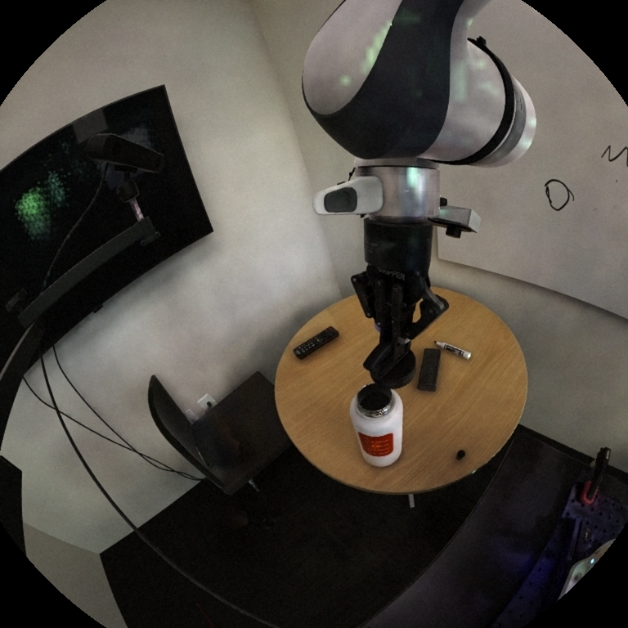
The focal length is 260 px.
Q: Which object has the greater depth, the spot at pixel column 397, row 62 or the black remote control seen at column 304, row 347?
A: black remote control seen at column 304, row 347
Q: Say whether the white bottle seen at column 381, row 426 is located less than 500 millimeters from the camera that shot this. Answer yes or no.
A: Yes.
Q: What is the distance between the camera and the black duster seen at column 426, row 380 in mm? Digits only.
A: 601
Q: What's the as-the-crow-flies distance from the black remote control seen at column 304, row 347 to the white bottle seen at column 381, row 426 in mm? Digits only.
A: 475
